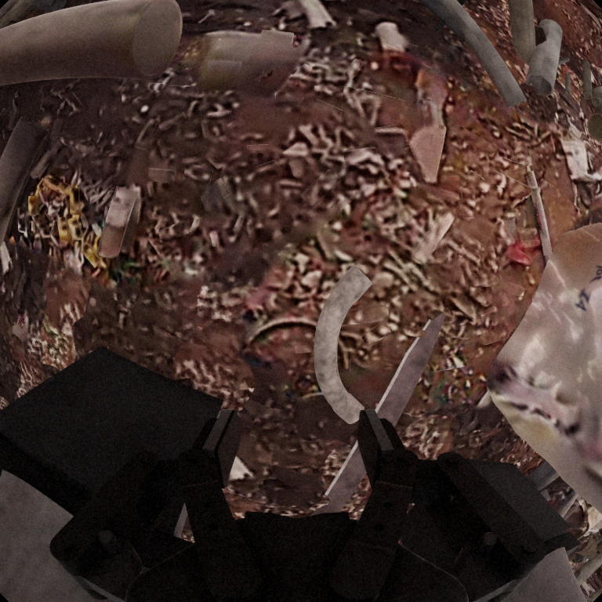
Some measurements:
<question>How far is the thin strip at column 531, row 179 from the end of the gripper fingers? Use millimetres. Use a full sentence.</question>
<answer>Measured from the fingertips, the thin strip at column 531, row 179 is 327mm away.</answer>
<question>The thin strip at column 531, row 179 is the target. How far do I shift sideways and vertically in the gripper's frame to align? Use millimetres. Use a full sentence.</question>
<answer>In the gripper's frame, pointing the fingers straight at the thin strip at column 531, row 179 calls for a shift of 249mm right and 180mm up.</answer>
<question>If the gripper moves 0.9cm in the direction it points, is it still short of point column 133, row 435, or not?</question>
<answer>yes</answer>
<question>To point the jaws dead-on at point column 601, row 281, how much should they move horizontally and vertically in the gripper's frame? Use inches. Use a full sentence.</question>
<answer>The in-plane displacement from the gripper axis to point column 601, row 281 amounts to 10.8in right and 3.0in up.</answer>
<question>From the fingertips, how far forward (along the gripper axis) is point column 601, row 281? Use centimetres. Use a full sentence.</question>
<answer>Projected onto the approach axis, the distance from the fingertips to point column 601, row 281 comes to 3.6cm.</answer>
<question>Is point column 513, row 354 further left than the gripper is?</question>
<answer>no</answer>
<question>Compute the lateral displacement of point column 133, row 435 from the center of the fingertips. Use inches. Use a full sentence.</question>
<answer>The off-center distance of point column 133, row 435 from the gripper centerline is 4.6in left.</answer>
